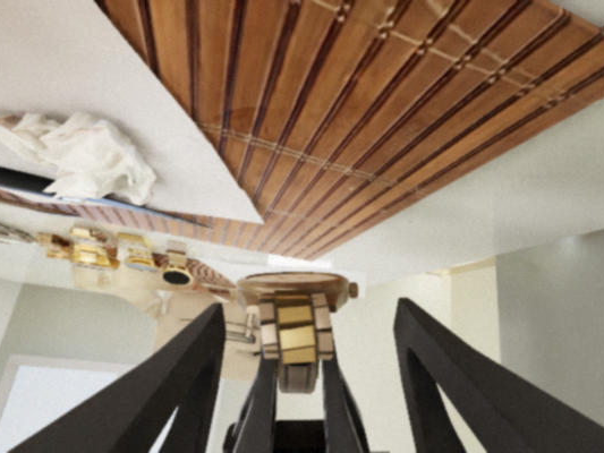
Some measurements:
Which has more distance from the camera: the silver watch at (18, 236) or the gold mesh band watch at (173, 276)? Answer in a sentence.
I think the gold mesh band watch.
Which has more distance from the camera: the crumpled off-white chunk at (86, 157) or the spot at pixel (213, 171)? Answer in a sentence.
I think the spot at pixel (213, 171).
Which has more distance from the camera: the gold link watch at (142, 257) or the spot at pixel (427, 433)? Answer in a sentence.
I think the gold link watch at (142, 257).
